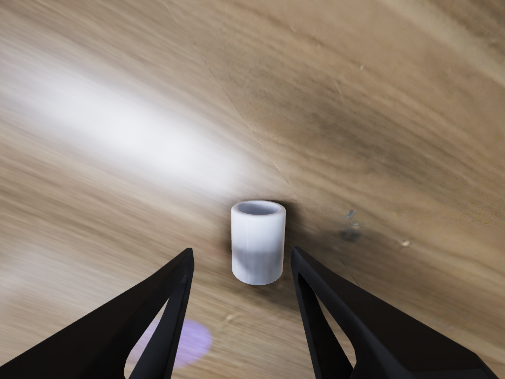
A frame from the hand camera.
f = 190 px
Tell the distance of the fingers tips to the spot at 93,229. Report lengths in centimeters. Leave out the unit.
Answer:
10.9
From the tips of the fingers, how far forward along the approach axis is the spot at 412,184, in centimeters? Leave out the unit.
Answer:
3.1
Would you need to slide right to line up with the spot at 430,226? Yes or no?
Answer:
yes
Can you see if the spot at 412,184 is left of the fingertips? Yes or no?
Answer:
no
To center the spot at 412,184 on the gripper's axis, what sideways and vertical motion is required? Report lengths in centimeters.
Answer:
12.0 to the right, 3.0 up
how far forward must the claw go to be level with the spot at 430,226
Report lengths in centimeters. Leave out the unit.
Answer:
2.5
